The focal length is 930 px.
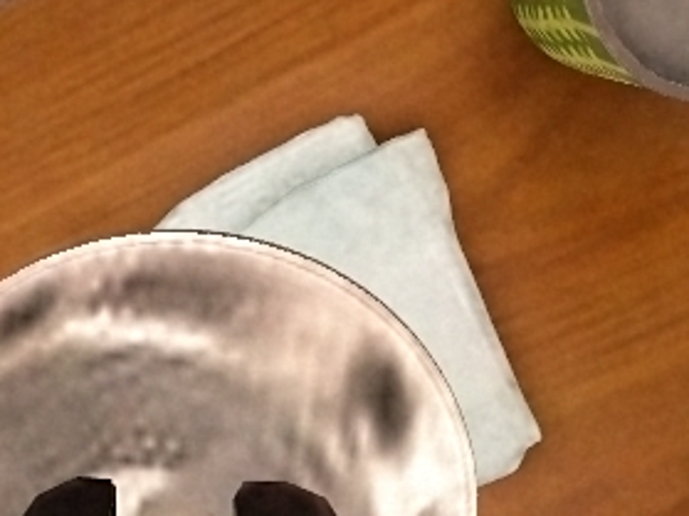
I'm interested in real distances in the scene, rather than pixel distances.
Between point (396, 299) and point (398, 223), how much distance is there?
0.02 metres

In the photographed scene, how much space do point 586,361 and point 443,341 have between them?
0.145 feet

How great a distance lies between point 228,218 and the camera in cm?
24.8

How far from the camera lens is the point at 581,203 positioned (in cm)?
26.5

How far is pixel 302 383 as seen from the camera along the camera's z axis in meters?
0.14

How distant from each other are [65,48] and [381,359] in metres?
0.14

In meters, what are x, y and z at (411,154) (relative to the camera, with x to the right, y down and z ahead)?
(0.016, -0.027, 0.246)

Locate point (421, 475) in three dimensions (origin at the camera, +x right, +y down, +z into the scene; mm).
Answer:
(11, 34, 147)

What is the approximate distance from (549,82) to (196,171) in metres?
0.09

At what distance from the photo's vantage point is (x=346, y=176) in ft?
0.81

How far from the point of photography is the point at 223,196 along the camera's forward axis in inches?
9.67

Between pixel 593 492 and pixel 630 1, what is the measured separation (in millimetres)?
150

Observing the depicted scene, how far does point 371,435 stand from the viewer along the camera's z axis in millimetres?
142

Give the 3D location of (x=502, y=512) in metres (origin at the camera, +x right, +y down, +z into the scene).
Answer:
(0.046, 0.077, 0.290)

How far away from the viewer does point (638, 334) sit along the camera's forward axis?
278 mm

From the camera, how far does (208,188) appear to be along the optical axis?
0.24m

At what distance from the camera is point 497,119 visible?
255mm

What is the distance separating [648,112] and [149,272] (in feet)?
0.56
